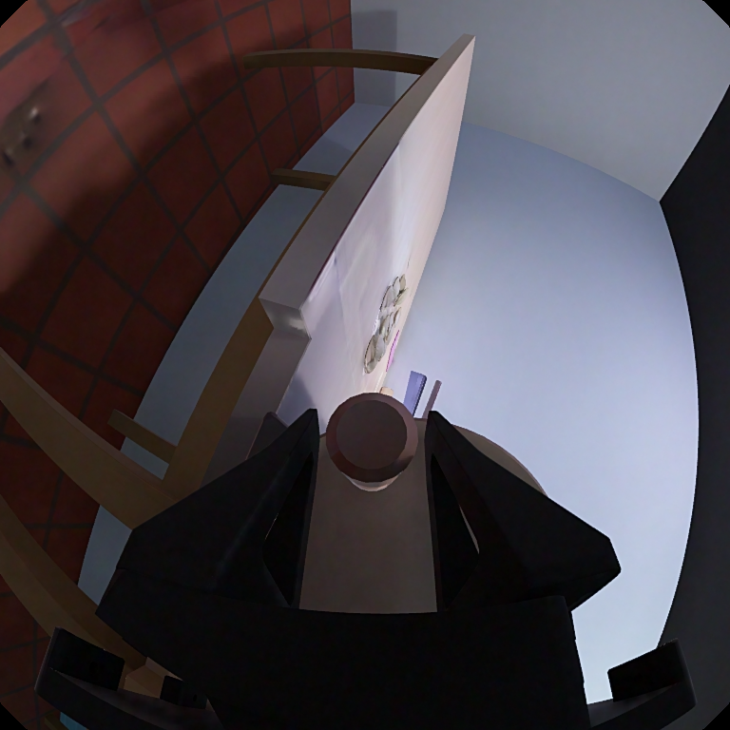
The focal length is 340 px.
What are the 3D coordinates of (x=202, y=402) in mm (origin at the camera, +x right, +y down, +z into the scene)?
(-153, 35, 298)

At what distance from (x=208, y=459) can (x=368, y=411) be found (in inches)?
9.87

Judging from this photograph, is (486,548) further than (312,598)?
No

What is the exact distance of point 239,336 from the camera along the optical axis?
0.33 meters

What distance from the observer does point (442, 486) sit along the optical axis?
0.10 meters

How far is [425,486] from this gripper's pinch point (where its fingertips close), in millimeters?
48

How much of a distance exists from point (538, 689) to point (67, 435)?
0.42 m

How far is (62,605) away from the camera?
172mm

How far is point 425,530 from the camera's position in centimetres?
13.5

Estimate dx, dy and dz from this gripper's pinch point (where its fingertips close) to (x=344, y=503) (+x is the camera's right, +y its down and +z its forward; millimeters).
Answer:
(-11, 40, 24)

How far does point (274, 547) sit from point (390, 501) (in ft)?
0.21

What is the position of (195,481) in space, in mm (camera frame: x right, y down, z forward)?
(-151, 104, 268)

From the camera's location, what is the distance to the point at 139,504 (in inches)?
9.58

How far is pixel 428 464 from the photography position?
10.8cm

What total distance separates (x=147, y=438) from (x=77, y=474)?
620 mm

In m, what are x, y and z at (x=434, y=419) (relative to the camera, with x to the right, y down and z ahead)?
(0.021, 0.017, 0.102)

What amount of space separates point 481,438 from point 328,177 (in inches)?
51.04

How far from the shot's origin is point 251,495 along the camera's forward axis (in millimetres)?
59

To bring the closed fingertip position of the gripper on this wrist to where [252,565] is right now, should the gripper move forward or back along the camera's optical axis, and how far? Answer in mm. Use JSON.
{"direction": "back", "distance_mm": 64}

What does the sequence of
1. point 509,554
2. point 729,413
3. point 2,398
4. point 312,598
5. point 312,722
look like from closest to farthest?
point 312,722 < point 509,554 < point 312,598 < point 2,398 < point 729,413

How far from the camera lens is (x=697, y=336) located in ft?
3.13

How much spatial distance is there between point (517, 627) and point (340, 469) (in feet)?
0.18

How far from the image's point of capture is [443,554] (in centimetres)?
8.7

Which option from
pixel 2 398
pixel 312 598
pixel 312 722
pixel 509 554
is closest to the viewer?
pixel 312 722

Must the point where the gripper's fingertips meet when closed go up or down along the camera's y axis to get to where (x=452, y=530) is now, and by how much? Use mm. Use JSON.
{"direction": "down", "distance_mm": 29}

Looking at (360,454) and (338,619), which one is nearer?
(338,619)
